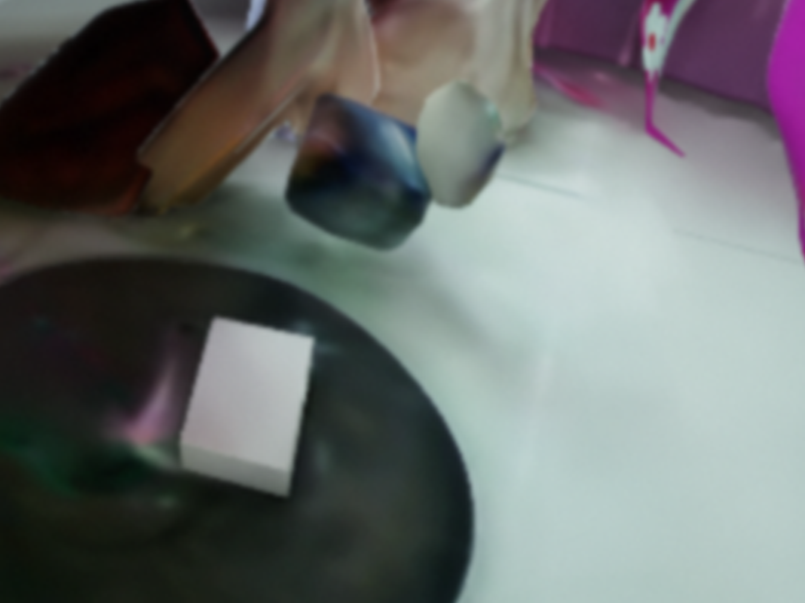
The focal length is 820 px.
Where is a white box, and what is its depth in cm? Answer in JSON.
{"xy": [243, 402], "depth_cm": 44.0}
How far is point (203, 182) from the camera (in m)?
0.62
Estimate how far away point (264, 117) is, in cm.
57.3
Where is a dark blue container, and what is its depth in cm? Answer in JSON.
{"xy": [371, 157], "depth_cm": 53.6}
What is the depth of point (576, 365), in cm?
55.8
